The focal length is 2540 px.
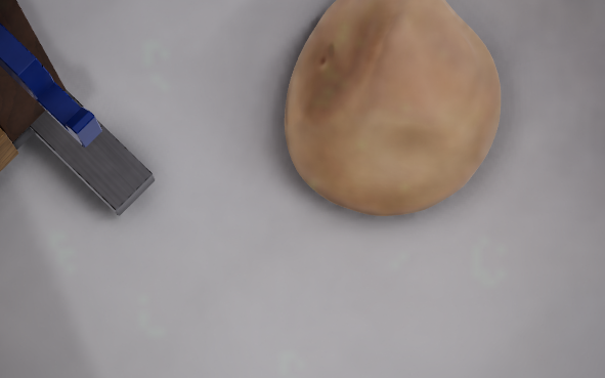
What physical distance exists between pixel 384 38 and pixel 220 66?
6.1 cm

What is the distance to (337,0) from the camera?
0.681 metres

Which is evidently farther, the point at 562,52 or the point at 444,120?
the point at 562,52

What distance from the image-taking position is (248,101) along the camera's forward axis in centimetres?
69.3

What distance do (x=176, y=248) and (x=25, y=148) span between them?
50mm

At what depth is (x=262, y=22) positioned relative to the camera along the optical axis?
69.8 centimetres

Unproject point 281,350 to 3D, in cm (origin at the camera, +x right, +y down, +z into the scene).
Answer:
(-0.6, 4.3, 68.0)

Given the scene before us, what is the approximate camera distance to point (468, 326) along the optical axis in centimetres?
68.0

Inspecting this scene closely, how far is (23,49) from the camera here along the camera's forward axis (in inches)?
23.02

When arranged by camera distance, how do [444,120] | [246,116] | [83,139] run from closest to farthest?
[83,139], [444,120], [246,116]

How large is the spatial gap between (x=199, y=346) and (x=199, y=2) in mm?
95

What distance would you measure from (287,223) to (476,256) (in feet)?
0.170

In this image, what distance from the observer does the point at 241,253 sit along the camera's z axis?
68.6cm

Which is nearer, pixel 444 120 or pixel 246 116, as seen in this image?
pixel 444 120

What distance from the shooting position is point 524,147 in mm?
689

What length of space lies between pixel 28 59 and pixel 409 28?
111 millimetres

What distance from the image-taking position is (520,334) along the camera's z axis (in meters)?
0.679

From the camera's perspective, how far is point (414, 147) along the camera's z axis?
2.149 feet

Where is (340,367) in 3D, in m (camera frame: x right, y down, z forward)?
(0.010, 0.048, 0.679)

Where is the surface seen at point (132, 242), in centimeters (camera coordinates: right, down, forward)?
(-4.6, 1.4, 68.7)

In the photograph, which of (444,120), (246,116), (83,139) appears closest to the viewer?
(83,139)

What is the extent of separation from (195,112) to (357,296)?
67 mm

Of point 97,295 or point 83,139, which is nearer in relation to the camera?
point 83,139
